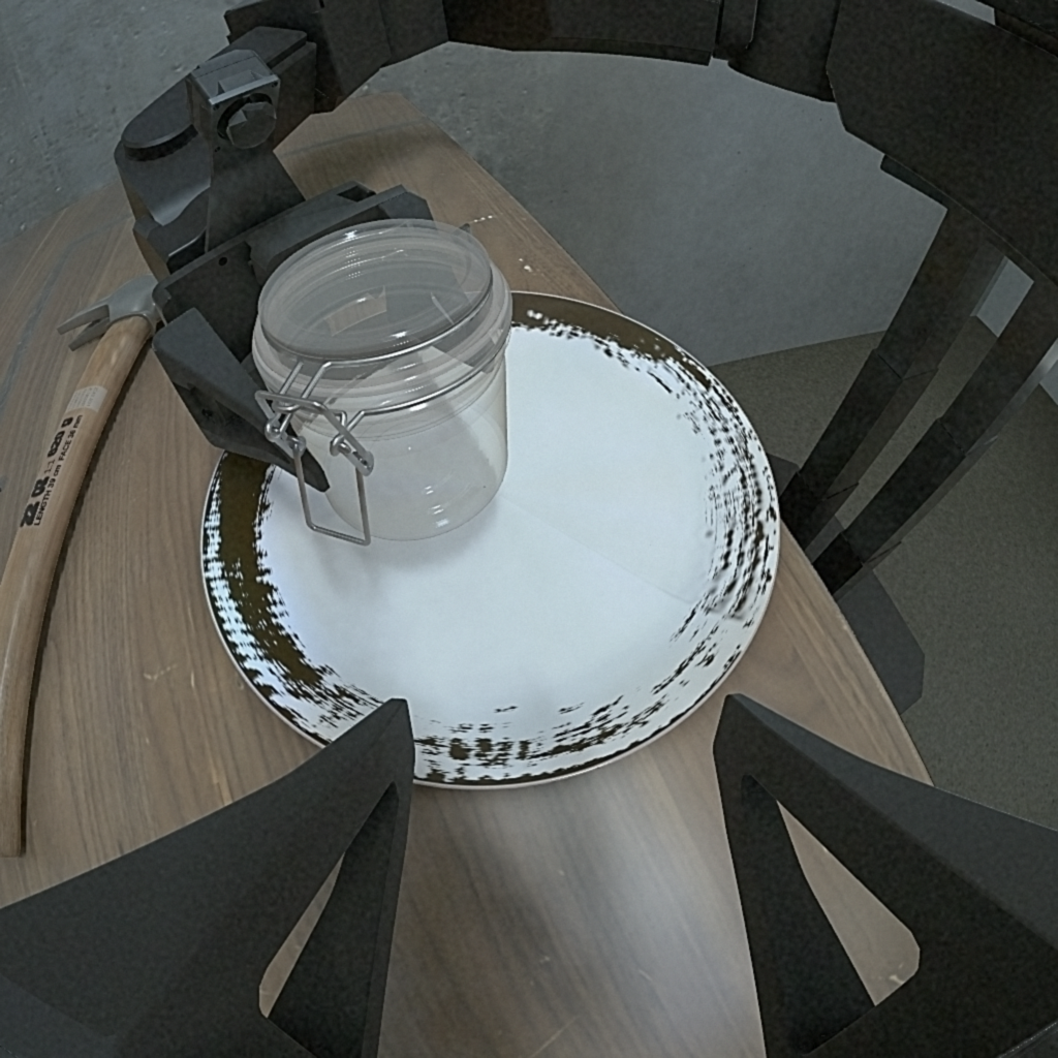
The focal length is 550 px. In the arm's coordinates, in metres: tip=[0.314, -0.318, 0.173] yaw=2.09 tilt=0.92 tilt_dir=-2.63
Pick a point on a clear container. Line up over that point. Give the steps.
Clear container: pixel (401, 449)
Spot straight below the gripper: (546, 774)
Gap right in the image ~ -0.043 m
Gap up in the image ~ 0.081 m
Image right, in the arm's axes = (cos(yaw), sin(yaw)) = (cos(2.09), sin(2.09)) = (-0.496, 0.868)
Image up, in the arm's axes = (-sin(yaw), cos(yaw)) = (-0.868, -0.496)
Move = gap right * image right + gap up * image up = -0.043 * (-0.496, 0.868) + 0.081 * (-0.868, -0.496) = (-0.049, -0.077) m
New position = tip + move = (0.314, -0.318) + (-0.049, -0.077) = (0.265, -0.395) m
Length of the move = sqrt((-0.049)**2 + (-0.077)**2) = 0.091 m
Lined up before moving (within 0.02 m)? 0.091 >= 0.02, so no
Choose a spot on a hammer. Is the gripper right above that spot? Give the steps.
Hammer: pixel (127, 317)
Spot straight below the gripper: (546, 774)
Gap right in the image ~ -0.286 m
Gap up in the image ~ 0.259 m
Image right, in the arm's axes = (cos(yaw), sin(yaw)) = (cos(2.09), sin(2.09)) = (-0.496, 0.868)
Image up, in the arm's axes = (-sin(yaw), cos(yaw)) = (-0.868, -0.496)
Move = gap right * image right + gap up * image up = -0.286 * (-0.496, 0.868) + 0.259 * (-0.868, -0.496) = (-0.083, -0.377) m
New position = tip + move = (0.314, -0.318) + (-0.083, -0.377) = (0.231, -0.695) m
Length of the move = sqrt((-0.083)**2 + (-0.377)**2) = 0.386 m
Lined up (within 0.02 m)? 0.386 >= 0.02, so no
